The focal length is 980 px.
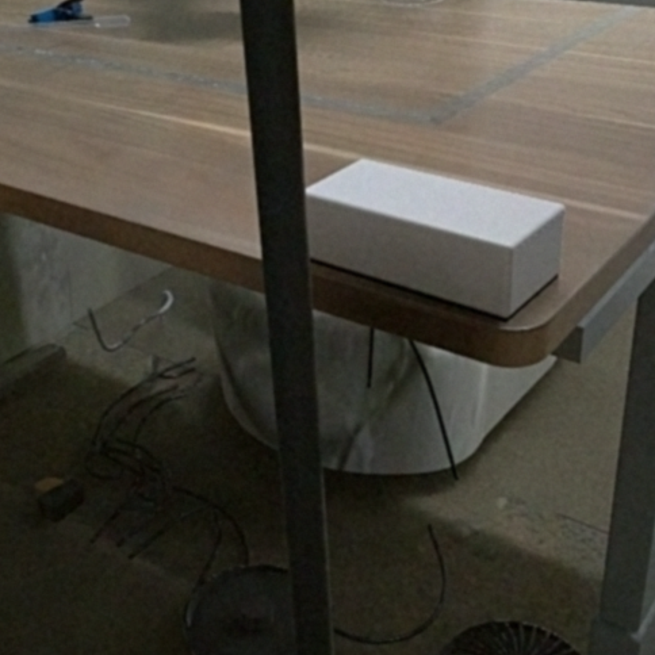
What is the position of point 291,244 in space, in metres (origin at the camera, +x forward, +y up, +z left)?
(0.463, 0.040, 0.017)

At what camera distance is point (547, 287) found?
0.55m

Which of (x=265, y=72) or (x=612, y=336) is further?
(x=612, y=336)

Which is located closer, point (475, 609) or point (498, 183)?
point (498, 183)

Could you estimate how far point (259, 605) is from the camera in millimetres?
1411

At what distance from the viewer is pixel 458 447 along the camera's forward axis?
5.430 ft

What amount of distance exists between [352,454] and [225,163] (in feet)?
3.20

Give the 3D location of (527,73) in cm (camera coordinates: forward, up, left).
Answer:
(90.4, 23.6, -18.6)

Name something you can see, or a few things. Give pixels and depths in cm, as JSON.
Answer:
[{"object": "white box", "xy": [485, 256], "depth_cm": 50.4}]

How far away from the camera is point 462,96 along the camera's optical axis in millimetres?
853

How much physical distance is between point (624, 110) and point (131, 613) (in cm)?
107.4

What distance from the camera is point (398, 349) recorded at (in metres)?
1.52

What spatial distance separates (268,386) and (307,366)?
1.16 meters

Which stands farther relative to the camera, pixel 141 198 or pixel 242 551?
pixel 242 551

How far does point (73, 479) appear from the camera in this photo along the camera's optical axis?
172.6cm

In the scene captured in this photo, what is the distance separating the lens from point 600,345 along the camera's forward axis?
2.09 m

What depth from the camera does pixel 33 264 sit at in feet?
6.99

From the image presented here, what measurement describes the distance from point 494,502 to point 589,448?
0.24 meters
